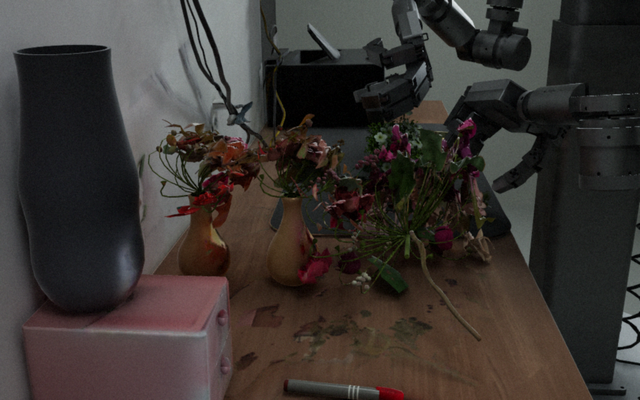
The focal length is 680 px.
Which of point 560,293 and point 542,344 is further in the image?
point 560,293

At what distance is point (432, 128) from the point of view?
1687mm

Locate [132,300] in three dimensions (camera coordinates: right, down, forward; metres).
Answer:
(-0.168, 0.090, 0.607)

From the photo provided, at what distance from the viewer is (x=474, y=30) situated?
1.501m

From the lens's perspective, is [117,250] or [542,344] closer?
[117,250]

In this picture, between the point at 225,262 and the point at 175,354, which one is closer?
the point at 175,354

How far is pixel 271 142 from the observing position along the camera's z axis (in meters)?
1.546

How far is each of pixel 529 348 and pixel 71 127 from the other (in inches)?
19.94

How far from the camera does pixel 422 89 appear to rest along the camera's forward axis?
1.125 metres

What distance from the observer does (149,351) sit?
55.8cm

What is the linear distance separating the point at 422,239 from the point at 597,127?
330 millimetres

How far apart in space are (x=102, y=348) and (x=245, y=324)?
236mm

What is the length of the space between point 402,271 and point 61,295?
472 millimetres

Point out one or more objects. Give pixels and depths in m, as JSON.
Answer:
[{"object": "dark vase", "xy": [67, 245], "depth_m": 0.547}, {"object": "blue-grey clip", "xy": [230, 120], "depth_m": 1.190}, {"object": "flower bouquet", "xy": [292, 153], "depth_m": 0.852}, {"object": "grey marker pen", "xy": [360, 395], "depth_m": 0.632}]

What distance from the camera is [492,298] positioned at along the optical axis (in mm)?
832

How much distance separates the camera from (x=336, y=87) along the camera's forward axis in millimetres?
1660

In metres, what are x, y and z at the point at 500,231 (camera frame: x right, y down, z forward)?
(0.273, 0.048, 1.029)

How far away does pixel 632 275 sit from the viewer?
260.0 cm
